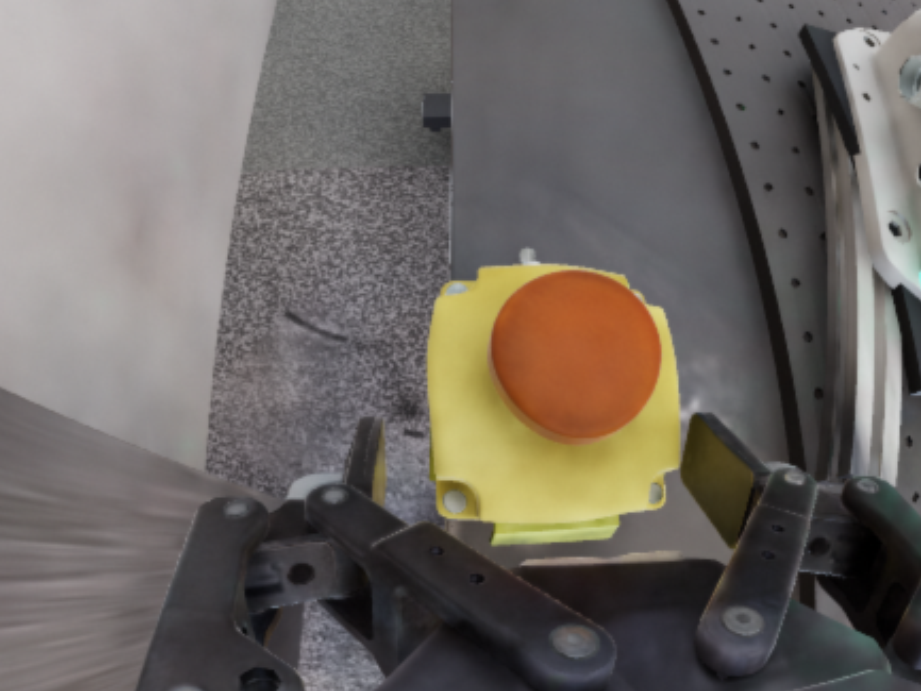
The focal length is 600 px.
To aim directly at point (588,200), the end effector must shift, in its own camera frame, up.
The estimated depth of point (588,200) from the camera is 26.0 centimetres.
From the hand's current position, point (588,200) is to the right.
